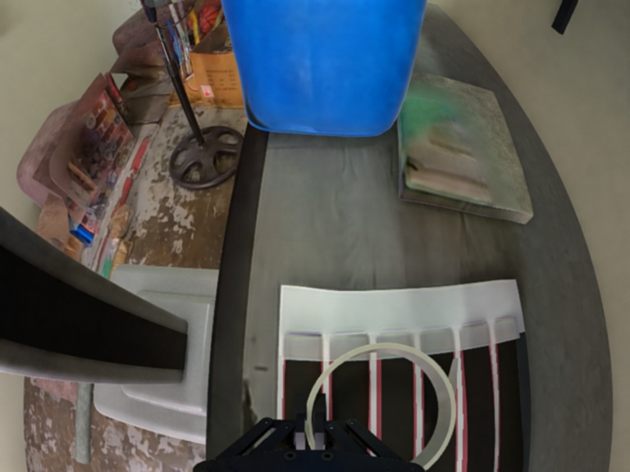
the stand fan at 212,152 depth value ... 129.2 cm
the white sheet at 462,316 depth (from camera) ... 21.0 cm
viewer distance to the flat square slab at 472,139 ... 28.1 cm
